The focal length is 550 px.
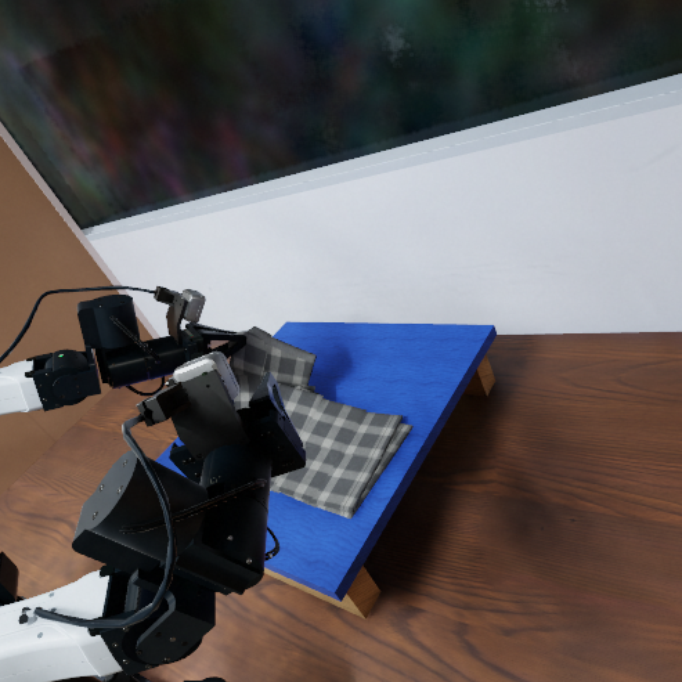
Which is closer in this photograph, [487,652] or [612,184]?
[487,652]

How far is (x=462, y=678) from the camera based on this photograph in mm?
598

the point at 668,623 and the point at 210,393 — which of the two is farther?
the point at 668,623

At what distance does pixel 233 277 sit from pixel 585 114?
0.860 m

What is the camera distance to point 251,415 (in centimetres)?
47.3

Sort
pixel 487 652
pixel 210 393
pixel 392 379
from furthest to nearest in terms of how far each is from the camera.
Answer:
pixel 392 379
pixel 487 652
pixel 210 393

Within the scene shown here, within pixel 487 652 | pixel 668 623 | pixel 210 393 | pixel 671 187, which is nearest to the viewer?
pixel 210 393

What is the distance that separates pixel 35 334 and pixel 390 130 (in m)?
1.054

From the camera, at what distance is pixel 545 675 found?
0.565 m

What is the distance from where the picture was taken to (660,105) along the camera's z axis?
0.686 metres

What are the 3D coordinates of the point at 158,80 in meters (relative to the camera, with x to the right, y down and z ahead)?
(-0.367, -0.523, 1.141)

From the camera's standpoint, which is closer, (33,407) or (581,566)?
(581,566)

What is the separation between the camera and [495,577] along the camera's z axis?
2.209 feet

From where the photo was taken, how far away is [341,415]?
842mm

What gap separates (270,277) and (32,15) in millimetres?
724

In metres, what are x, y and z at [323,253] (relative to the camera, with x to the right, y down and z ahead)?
(-0.036, -0.179, 1.146)

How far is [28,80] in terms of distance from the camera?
4.382 ft

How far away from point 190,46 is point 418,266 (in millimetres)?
587

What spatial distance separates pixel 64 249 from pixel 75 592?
1.285m

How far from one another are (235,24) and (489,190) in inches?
20.66

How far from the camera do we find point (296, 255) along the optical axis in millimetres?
1187

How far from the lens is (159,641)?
1.292ft

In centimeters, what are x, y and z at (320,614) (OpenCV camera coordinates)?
(-2.7, 36.8, 73.6)
